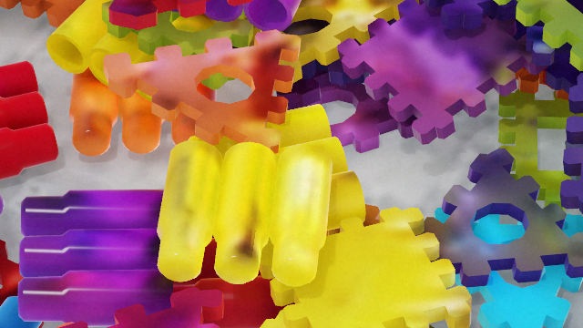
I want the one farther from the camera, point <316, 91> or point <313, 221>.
Of point <316, 91> and point <313, 221>, the more remote from the camera is point <316, 91>.
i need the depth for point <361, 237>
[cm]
Relative to the camera, point <361, 237> sits at a depth of 51.2 cm.
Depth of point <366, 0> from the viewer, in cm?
The depth of point <366, 0> is 58.6 cm.
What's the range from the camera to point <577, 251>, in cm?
The picture puts point <577, 251> at a depth of 51.9 cm.
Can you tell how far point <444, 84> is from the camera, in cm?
The scene depth at point <444, 84> is 55.1 cm.
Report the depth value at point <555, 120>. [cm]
In this image, the depth of point <555, 120> is roughly 56.7 cm.
